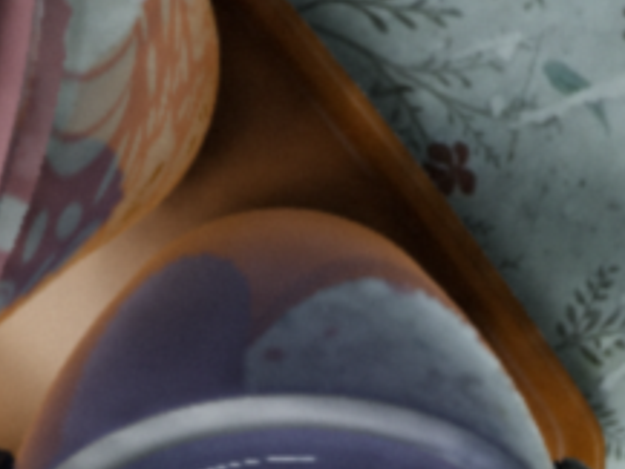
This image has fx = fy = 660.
Please tell me the depth of point (609,381) as seen from the camera.
Answer:
around 0.169 meters
Estimate the true distance between point (246,277) and point (609,381).
Answer:
around 0.128 meters
Is the camera more than 0.021 meters away from point (82,35)?
Answer:
yep
Is point (237,404) more than 0.028 meters from where the picture was taken?
Answer:
yep
By how much does the camera's distance to point (537,110) exceed its distance to point (220,404)?
Answer:
around 0.091 meters
